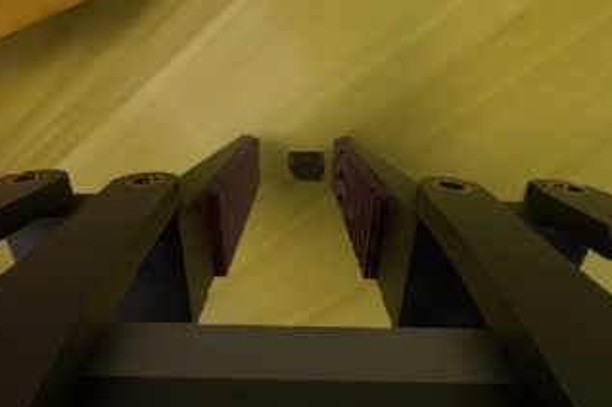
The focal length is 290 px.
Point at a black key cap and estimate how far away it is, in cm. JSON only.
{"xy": [304, 162], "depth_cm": 14.1}
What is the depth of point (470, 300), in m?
0.050
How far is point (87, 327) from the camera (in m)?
0.021
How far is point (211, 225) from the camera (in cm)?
6.2
